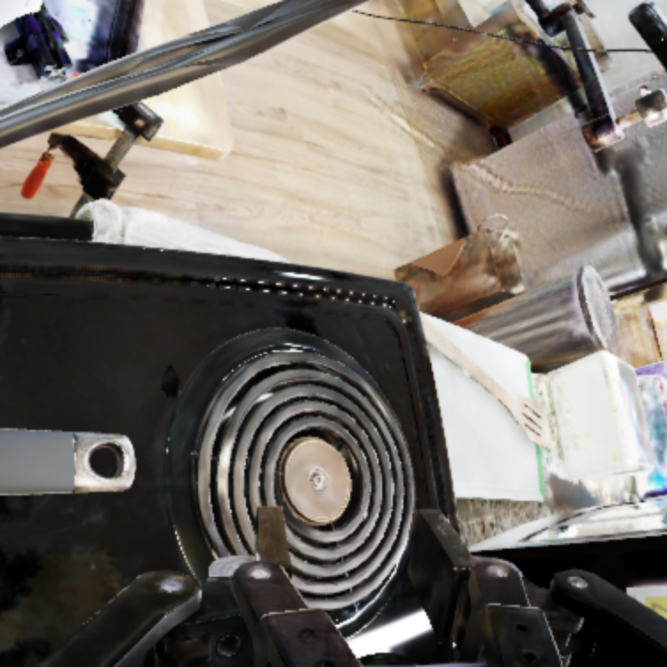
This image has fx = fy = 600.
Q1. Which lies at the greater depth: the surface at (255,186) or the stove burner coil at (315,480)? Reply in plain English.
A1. As for the surface at (255,186) and the stove burner coil at (315,480), the farther away is the surface at (255,186).

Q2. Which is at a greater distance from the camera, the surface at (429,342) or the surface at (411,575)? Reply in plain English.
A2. Between the surface at (429,342) and the surface at (411,575), the more distant from the lens is the surface at (429,342).

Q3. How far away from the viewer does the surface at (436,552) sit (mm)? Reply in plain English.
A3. The distance from the camera to the surface at (436,552) is 145 millimeters.

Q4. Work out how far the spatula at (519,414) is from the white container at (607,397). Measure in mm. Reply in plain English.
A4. From the spatula at (519,414) to the white container at (607,397) it is 161 millimeters.

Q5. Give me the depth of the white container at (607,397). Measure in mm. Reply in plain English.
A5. The distance from the camera to the white container at (607,397) comes out to 794 millimeters.

